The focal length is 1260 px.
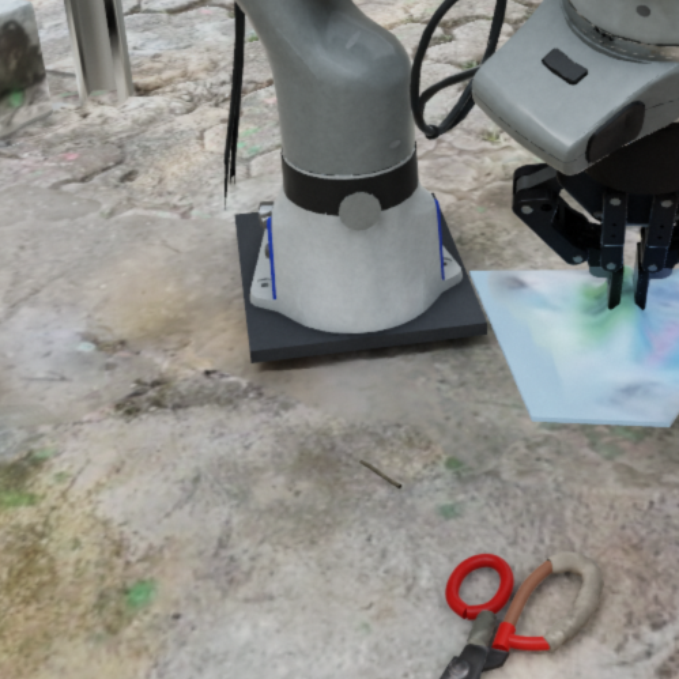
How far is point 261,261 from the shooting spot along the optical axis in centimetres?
114.2

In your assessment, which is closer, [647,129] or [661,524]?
[647,129]

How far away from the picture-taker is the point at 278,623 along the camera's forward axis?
33.27 inches

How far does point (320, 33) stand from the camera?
0.944 metres

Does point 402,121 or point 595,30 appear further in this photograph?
point 402,121

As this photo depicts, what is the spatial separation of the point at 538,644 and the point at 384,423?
24.7 cm

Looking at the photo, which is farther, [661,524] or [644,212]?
[661,524]

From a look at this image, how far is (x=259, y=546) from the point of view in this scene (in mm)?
900

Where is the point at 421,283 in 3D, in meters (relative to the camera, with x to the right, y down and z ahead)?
(0.069, -0.048, 1.069)

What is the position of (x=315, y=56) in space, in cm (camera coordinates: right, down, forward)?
(-1.9, -21.4, 94.1)

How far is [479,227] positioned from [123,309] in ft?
1.157

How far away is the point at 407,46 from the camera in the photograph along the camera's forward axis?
1.586m

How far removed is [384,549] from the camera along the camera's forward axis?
89.0cm

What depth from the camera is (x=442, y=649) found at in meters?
0.816

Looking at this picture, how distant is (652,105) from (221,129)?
961mm

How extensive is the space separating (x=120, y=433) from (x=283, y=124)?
0.904 feet

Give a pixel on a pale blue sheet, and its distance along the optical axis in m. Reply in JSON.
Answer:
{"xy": [573, 377], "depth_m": 0.682}

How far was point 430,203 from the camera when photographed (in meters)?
1.058
